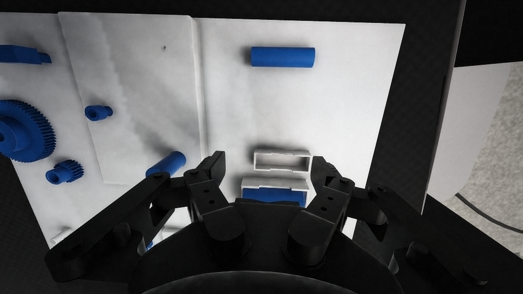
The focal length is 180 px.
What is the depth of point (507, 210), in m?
1.091
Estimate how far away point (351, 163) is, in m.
0.185
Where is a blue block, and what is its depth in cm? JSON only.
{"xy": [14, 52], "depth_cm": 14.1}
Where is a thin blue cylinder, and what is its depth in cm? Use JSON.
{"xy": [257, 56], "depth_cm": 14.4}
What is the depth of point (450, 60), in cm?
15.9
